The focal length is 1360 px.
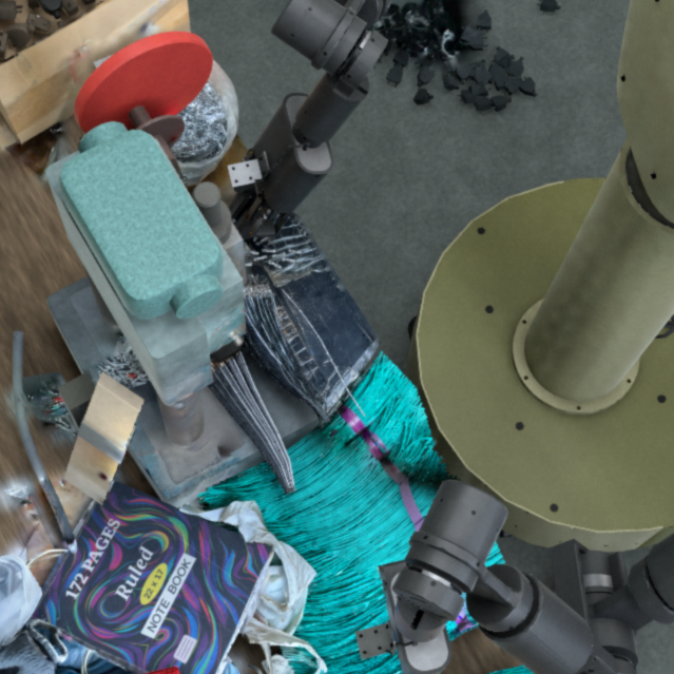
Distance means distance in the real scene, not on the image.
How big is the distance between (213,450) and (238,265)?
275 mm

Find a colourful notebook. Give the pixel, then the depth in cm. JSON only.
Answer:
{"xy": [173, 595], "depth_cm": 148.9}

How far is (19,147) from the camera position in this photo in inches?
68.06

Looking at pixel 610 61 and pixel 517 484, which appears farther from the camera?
pixel 610 61

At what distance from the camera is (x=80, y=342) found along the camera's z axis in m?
1.577

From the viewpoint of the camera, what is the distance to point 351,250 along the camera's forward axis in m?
2.470

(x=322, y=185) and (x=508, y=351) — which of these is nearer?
(x=508, y=351)

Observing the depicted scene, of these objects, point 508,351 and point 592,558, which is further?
point 508,351

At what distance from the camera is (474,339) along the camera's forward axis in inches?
80.85

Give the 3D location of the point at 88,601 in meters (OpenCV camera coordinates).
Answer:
(-0.278, 0.295, 1.509)

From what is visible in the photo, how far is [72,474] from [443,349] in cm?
76.6

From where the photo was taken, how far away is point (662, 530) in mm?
1988

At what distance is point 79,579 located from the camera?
152.4 centimetres

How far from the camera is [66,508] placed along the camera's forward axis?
157.3 cm

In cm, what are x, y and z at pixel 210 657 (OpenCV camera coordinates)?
(-13.6, 34.3, 145.0)

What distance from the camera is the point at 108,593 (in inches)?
59.39

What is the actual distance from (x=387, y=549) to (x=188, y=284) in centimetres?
49.1

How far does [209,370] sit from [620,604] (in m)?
0.447
